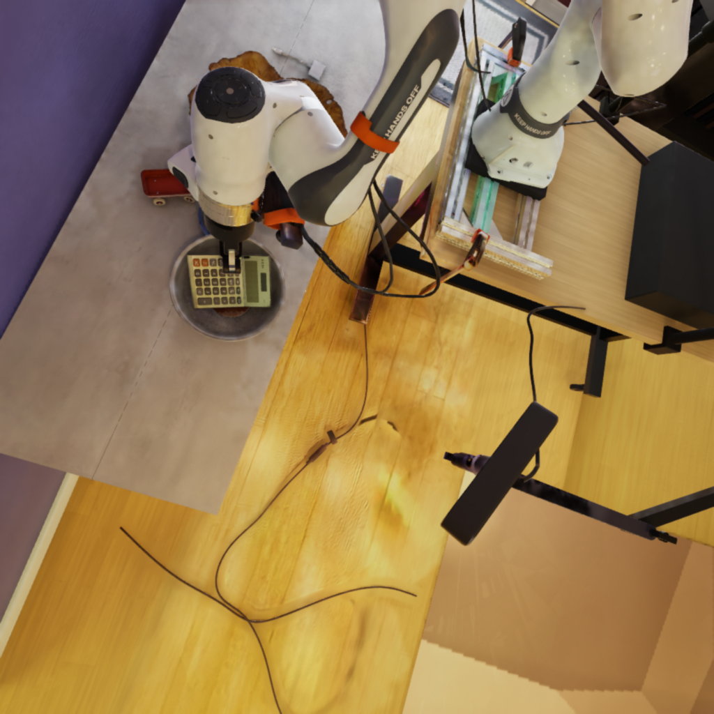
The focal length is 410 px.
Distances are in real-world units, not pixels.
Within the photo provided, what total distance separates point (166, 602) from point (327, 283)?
1.280 metres

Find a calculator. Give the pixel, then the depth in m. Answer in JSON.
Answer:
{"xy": [204, 282], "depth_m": 0.739}

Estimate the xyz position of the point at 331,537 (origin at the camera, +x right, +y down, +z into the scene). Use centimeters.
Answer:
(-9.8, 69.3, 157.6)

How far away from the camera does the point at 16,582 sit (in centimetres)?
120.3

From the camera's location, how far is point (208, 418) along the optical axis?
2.544 feet

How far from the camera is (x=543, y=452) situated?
1.869 m

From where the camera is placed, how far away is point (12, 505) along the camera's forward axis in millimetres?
991

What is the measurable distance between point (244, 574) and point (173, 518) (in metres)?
0.325

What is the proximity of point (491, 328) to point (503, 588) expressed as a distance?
1.118 m

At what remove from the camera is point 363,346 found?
168.7 cm

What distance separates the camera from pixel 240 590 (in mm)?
1466

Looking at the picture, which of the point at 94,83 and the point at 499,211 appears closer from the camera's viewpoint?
the point at 94,83

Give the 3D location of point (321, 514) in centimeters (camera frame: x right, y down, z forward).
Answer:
(-13.8, 60.4, 157.4)

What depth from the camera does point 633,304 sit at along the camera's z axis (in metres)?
1.070

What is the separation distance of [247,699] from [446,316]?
1626mm

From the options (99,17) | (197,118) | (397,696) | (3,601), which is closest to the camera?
(197,118)

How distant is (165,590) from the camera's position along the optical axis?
1400 millimetres

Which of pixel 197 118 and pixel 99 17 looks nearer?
pixel 197 118
